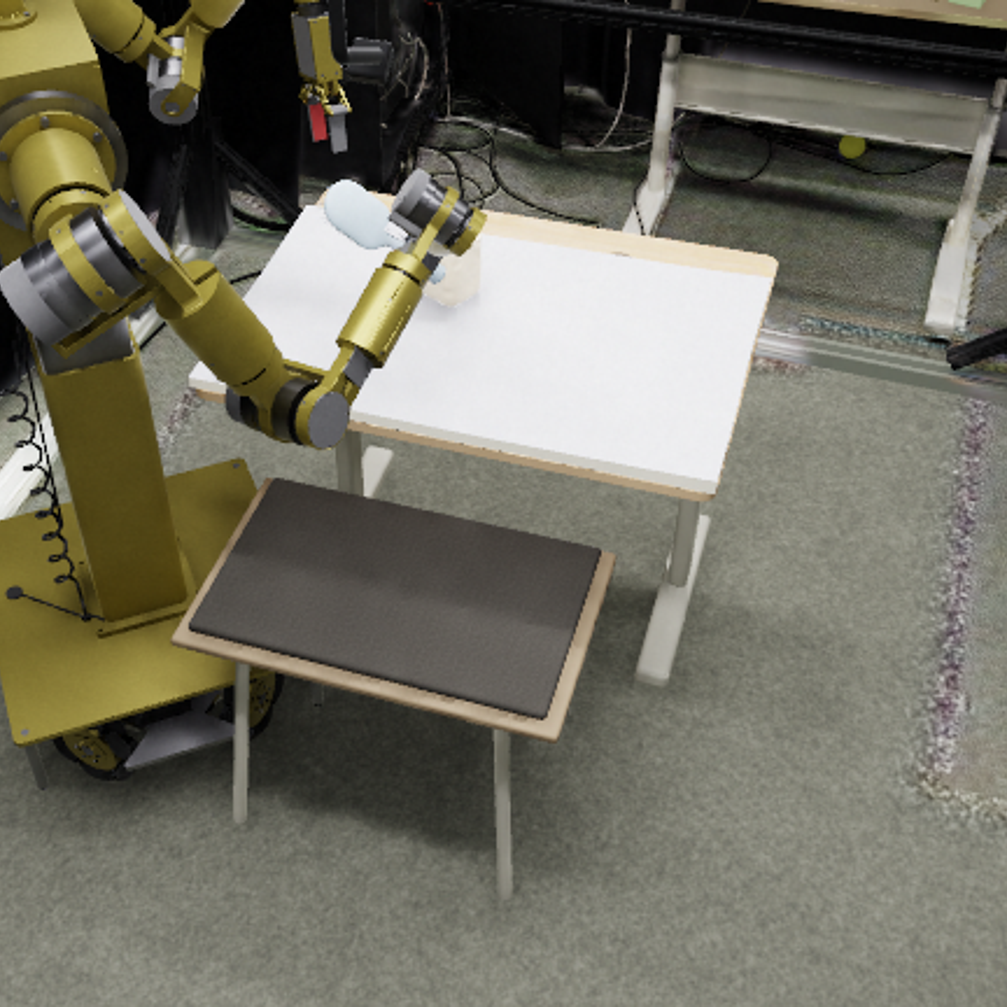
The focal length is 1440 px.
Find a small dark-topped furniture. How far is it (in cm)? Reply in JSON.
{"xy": [416, 611], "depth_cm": 212.7}
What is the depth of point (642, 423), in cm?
206.5
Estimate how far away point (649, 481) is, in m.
2.01
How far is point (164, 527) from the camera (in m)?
2.25
